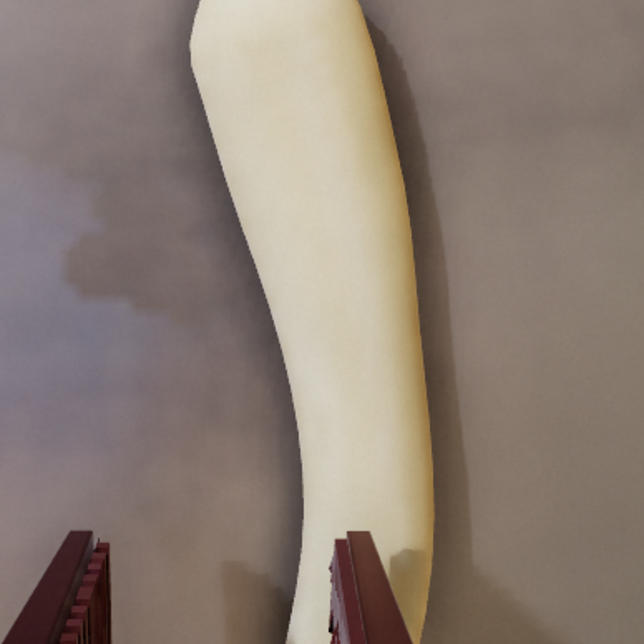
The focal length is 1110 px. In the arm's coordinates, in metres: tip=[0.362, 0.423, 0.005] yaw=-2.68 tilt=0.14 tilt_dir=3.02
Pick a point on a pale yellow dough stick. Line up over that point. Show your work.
Pale yellow dough stick: at (312, 229)
Where the gripper would land: (204, 480)
Offset right in the picture ~ 0.018 m
Offset up in the picture ~ 0.057 m
Picture right, in the arm's axes = (cos(yaw), sin(yaw)) = (cos(-2.68), sin(-2.68)) = (-0.895, -0.445)
Picture up, in the arm's axes = (-sin(yaw), cos(yaw)) = (0.445, -0.895)
Move = offset right * picture right + offset up * picture up = 0.018 * (-0.895, -0.445) + 0.057 * (0.445, -0.895) = (0.009, -0.059) m
Target = tip + move = (0.362, 0.423) + (0.009, -0.059) = (0.371, 0.364) m
Distance to move = sqrt(0.009**2 + (-0.059)**2) = 0.060 m
Lined up before moving (within 0.02 m)? 0.060 >= 0.02, so no
